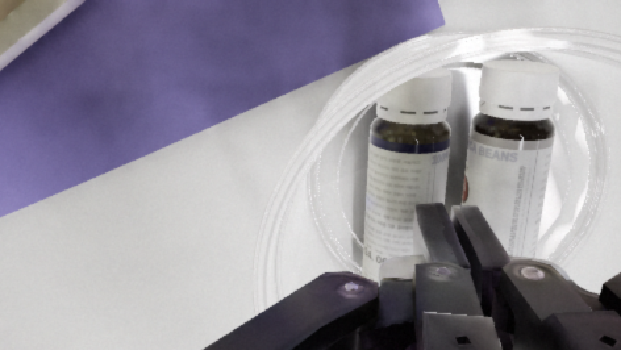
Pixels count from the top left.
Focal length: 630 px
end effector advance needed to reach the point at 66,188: 4.5 cm
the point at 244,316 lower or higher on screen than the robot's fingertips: lower
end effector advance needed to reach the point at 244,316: 4.5 cm
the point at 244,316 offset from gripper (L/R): 6.0 cm to the left
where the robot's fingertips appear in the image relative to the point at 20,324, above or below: above
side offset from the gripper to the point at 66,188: 11.9 cm to the left
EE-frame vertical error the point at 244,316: 5.3 cm down
